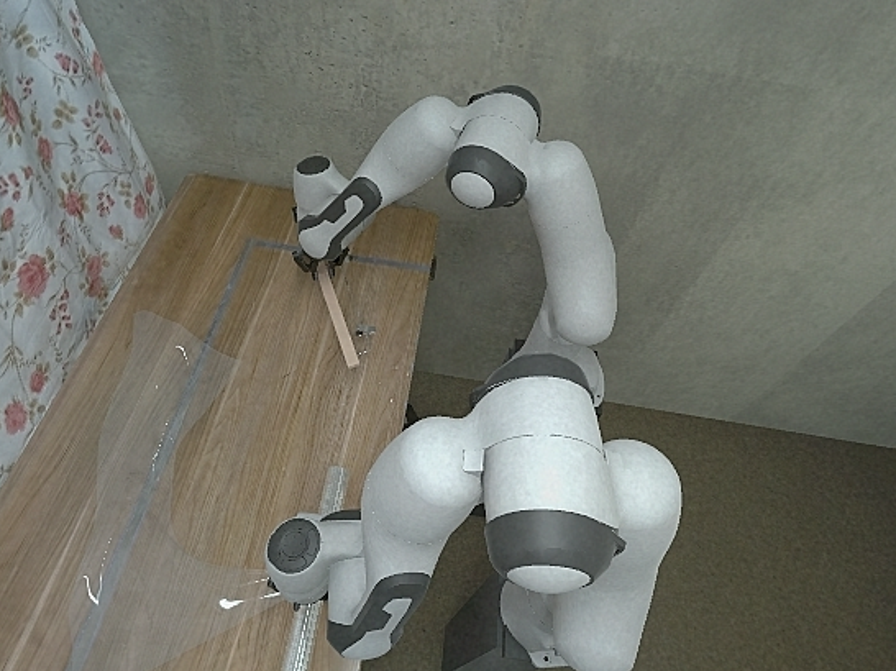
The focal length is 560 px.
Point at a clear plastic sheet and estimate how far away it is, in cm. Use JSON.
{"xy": [186, 602], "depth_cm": 93.6}
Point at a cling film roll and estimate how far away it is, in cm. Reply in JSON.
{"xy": [299, 634], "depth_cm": 93.0}
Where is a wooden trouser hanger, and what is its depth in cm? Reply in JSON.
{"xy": [337, 309], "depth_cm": 132.6}
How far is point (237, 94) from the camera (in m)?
1.401
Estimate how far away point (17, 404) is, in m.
1.092
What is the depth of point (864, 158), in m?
1.313
